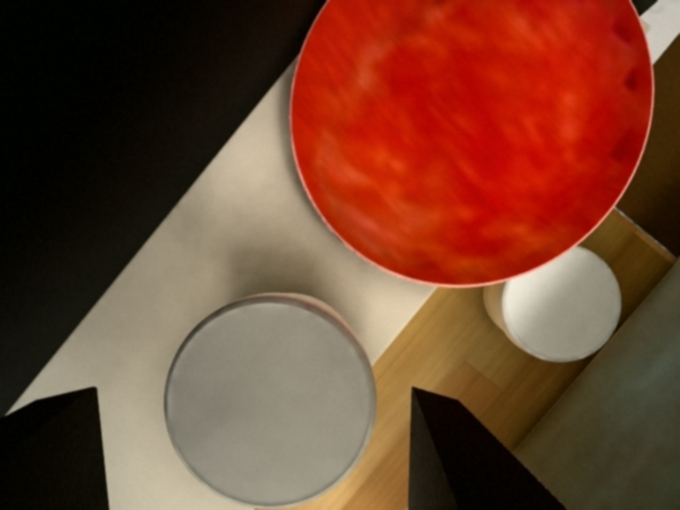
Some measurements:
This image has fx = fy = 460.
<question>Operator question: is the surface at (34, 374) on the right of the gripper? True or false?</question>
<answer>False</answer>
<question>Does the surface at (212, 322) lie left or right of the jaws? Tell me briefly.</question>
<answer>Measured against the claw, the surface at (212, 322) lies left.</answer>
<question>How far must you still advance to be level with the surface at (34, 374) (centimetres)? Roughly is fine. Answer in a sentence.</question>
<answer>The surface at (34, 374) lies ahead of the gripper tips, along the gripper axis, by 5 cm.</answer>
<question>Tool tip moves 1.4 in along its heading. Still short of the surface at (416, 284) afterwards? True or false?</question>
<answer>True</answer>
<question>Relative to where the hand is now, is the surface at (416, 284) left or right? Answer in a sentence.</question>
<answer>From the hand's current position, the surface at (416, 284) is to the right.</answer>
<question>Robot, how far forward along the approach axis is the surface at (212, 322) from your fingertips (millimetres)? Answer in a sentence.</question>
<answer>The surface at (212, 322) lies ahead of the gripper tips, along the gripper axis, by 16 mm.</answer>
